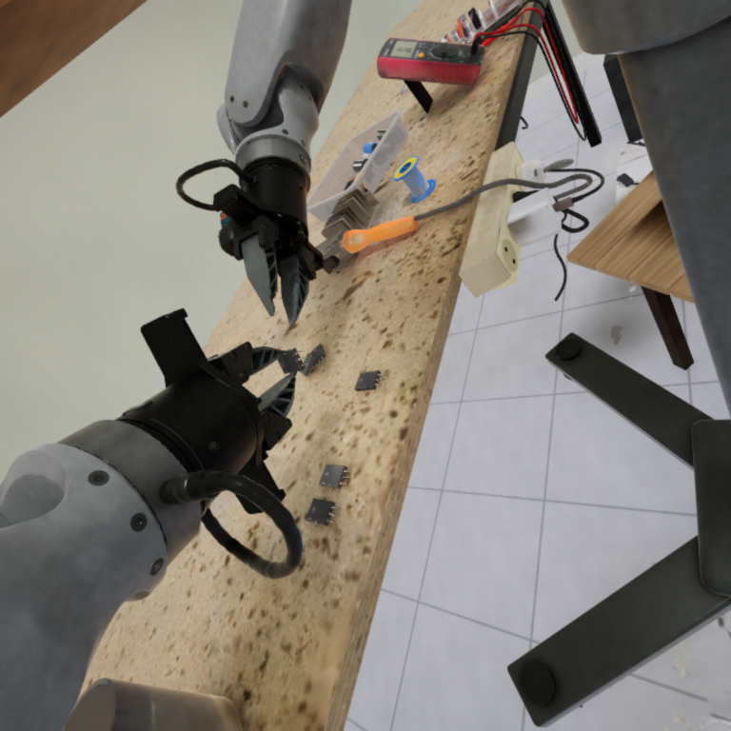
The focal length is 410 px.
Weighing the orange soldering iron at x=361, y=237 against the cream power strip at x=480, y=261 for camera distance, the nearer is the cream power strip.
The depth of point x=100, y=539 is 0.146 m.
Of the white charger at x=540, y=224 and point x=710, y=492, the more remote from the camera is point x=710, y=492.
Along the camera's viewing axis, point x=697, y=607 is 0.606 m out.
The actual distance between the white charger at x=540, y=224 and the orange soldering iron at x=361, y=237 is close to 0.226 m.
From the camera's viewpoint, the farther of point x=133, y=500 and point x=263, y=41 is point x=263, y=41.
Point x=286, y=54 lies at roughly 0.405 m from the camera.
